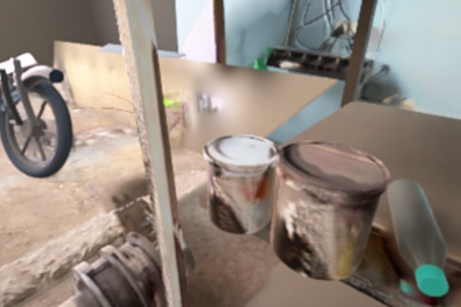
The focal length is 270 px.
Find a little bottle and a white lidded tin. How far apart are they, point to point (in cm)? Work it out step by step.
Little bottle: at (412, 208), depth: about 29.5 cm
White lidded tin: at (247, 171), depth: about 26.8 cm
Gap in the image plane: about 18.8 cm
Depth gap = 29.5 - 26.8 = 2.7 cm
Distance = sqrt(gap in the image plane^2 + depth gap^2) = sqrt(18.8^2 + 2.7^2) = 19.0 cm
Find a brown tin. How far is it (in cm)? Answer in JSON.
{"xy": [333, 243], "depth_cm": 23.4}
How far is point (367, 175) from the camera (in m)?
0.244
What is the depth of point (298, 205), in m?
0.234
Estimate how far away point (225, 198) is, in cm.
29.0
